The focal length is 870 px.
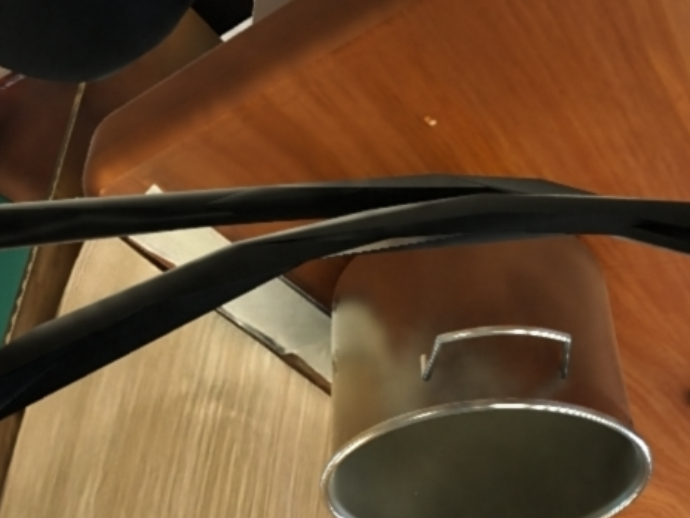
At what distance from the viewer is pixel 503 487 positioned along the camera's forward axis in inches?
11.48

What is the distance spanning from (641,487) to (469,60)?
131 mm

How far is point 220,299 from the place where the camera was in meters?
0.07

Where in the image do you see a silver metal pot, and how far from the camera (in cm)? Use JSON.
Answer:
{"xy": [490, 448], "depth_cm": 30.2}

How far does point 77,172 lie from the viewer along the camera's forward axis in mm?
275

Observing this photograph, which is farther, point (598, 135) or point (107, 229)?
point (598, 135)

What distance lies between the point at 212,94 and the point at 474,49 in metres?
0.07

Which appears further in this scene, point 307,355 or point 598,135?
point 307,355

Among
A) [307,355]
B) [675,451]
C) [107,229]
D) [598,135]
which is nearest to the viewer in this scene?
[107,229]

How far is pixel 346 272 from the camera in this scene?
27.2 cm

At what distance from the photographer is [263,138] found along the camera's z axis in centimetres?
23.7

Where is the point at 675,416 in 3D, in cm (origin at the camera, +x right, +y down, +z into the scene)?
(13.7, 6.5, 34.9)

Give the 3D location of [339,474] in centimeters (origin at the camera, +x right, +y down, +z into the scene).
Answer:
(-0.2, 6.6, 26.4)

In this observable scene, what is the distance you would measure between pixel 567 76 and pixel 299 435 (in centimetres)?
16.2

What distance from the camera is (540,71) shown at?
21.7 cm

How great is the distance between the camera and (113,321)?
0.205 ft

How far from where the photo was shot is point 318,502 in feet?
1.01

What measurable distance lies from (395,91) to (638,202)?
15.5cm
